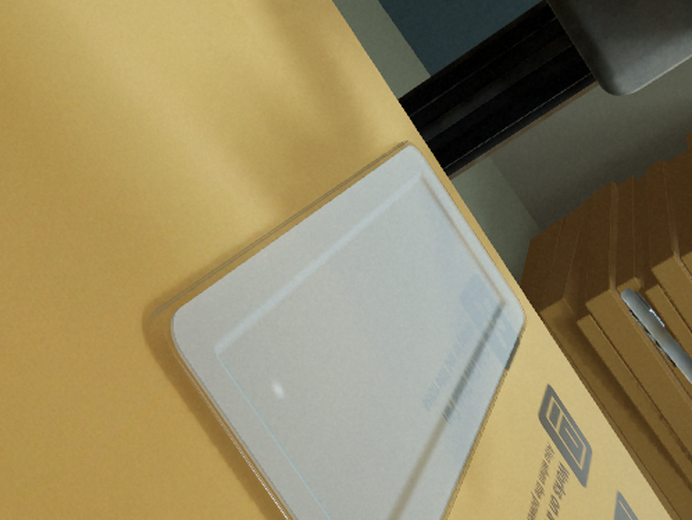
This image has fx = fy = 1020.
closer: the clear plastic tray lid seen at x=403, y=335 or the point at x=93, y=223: point at x=93, y=223
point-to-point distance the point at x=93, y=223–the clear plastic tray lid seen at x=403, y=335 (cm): 16
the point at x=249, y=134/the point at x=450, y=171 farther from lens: point at x=450, y=171
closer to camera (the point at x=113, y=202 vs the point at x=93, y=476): point at x=93, y=476
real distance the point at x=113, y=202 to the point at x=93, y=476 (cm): 9
